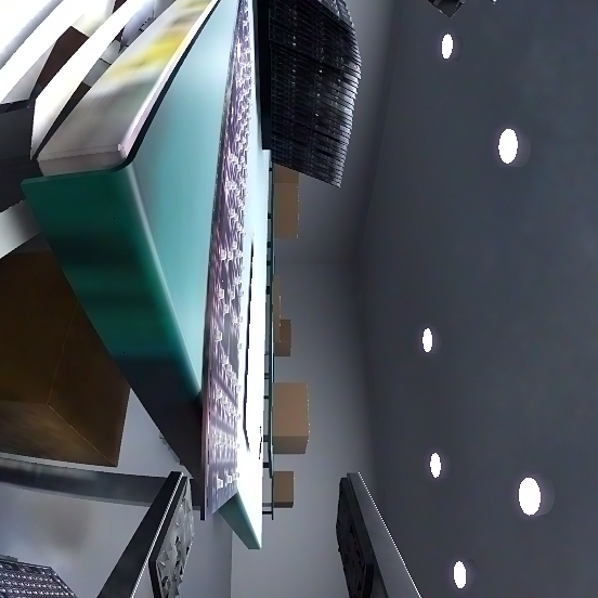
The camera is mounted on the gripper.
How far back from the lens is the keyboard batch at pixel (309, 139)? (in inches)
22.9 in
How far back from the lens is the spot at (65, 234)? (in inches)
3.2 in
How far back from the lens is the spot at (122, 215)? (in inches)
3.1 in
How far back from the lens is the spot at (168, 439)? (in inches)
7.1 in
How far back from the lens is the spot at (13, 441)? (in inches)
24.5 in
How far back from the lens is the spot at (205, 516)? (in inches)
5.2 in
